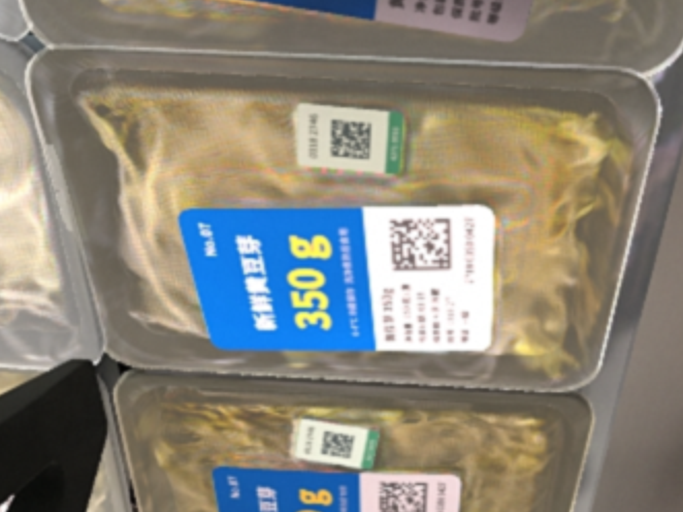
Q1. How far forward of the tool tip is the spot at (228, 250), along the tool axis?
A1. roughly 13.4 cm

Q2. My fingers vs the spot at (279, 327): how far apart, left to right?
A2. left by 4.9 cm

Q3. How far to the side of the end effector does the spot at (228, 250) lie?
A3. left by 6.3 cm

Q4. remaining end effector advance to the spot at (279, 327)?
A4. roughly 13.6 cm

